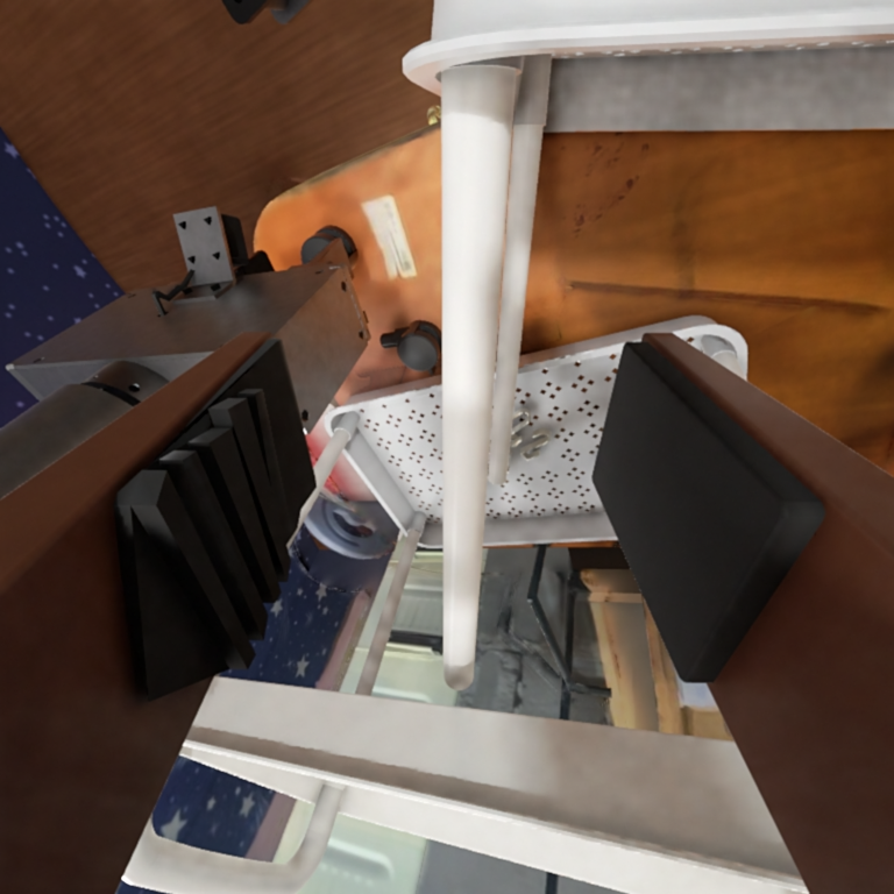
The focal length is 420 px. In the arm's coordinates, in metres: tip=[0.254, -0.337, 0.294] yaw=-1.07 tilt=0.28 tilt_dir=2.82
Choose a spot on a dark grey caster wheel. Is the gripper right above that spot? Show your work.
Dark grey caster wheel: pixel (427, 340)
Where the gripper would land: (544, 129)
Offset right in the image ≈ -0.071 m
Offset up in the image ≈ -0.139 m
Image right, in the arm's axes = (cos(yaw), sin(yaw)) = (cos(-1.07), sin(-1.07)) = (0.480, -0.877)
Image up, in the arm's axes = (-sin(yaw), cos(yaw)) = (0.877, 0.480)
Move = offset right × image right + offset up × image up = -0.071 × (0.480, -0.877) + (-0.139) × (0.877, 0.480) = (-0.156, -0.004) m
Goal = tip + move = (0.254, -0.337) + (-0.156, -0.004) = (0.098, -0.341) m
Length of the move = √((-0.156)² + (-0.004)²) = 0.156 m
Lined up (within 0.02 m)? 0.156 ≥ 0.02, so no
